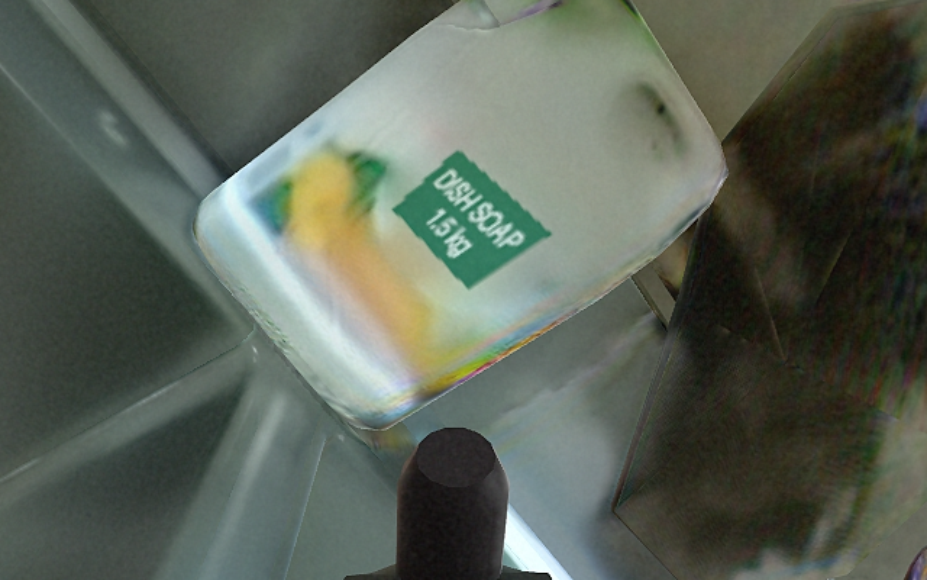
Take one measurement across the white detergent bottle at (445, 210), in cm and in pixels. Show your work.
Real size ~ 22.8 cm
Opposite edges: (272, 339), (663, 50)
Size in pixels = sqrt((663 - 272)**2 + (339 - 50)**2) = 486 px
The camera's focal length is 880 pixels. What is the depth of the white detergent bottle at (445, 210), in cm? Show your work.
Depth = focal length * real size / size in pixels = 880 * 22.8 / 486 = 41.3 cm
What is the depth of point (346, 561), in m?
0.50
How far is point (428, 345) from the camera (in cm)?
42.9
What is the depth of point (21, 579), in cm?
37.4
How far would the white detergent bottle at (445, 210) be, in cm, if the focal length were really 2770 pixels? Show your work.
Depth = focal length * real size / size in pixels = 2770 * 22.8 / 486 = 130.0 cm
